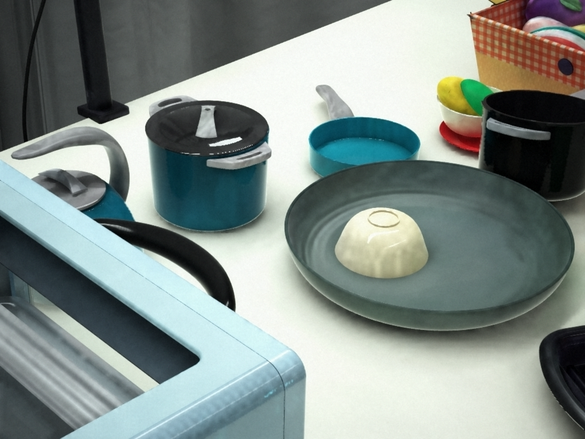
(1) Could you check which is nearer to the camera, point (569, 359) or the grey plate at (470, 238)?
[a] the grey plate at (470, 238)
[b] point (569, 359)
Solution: [b]
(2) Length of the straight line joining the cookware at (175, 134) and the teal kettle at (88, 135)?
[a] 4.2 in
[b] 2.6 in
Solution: [a]
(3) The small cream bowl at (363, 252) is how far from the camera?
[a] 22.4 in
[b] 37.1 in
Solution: [b]
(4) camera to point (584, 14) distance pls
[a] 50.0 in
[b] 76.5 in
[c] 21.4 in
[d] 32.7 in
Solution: [a]
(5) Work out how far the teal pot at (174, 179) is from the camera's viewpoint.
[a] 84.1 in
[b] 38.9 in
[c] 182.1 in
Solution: [b]
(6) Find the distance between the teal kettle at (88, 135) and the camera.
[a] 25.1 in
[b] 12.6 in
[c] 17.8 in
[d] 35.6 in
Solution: [d]
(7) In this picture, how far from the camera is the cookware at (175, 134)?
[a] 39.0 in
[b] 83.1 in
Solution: [a]
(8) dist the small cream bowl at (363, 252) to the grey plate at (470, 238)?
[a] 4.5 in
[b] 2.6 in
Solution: [a]
